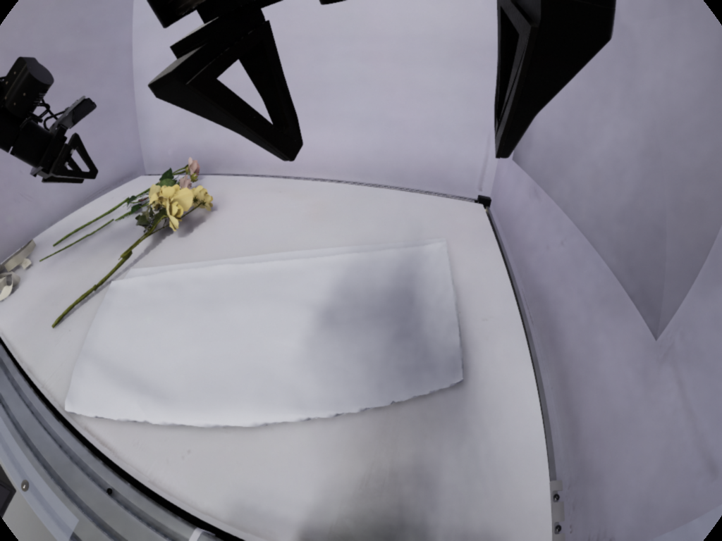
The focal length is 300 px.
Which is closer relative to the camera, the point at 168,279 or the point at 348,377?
the point at 348,377

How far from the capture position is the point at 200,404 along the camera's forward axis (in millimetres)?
218

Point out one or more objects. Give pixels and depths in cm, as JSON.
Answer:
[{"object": "white wrapping paper", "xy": [278, 370], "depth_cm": 26.5}, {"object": "yellow flowers", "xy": [168, 208], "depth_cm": 43.4}, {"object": "cream ribbon", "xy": [25, 262], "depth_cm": 36.3}]

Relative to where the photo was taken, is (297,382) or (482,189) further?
(482,189)

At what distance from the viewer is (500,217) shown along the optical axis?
0.57 metres

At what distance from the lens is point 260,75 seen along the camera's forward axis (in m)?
0.12

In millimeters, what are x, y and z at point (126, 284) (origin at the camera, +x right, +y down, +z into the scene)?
(-341, 20, 345)

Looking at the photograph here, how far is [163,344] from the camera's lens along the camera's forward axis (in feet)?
0.89

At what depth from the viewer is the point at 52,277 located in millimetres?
343

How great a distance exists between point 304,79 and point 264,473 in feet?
2.48

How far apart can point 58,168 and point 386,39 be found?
66.7cm

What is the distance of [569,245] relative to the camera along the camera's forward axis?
0.27m

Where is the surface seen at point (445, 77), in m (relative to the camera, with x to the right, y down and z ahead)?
(0.189, -0.428, 0.555)

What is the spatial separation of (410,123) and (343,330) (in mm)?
533

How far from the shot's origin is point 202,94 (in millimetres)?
84

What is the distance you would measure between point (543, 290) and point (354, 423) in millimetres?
267

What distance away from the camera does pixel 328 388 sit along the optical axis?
0.25 meters

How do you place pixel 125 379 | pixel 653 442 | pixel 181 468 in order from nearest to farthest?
pixel 653 442
pixel 181 468
pixel 125 379
